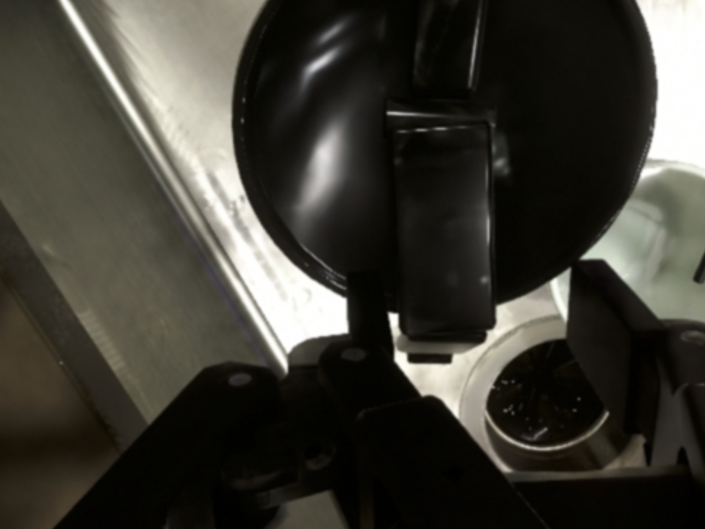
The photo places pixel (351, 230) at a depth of 18 cm.
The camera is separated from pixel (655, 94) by 16 cm.
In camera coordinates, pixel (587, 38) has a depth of 16 cm.
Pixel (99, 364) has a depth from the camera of 21 cm.
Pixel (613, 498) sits 9 cm from the camera.
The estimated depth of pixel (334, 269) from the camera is 18 cm.
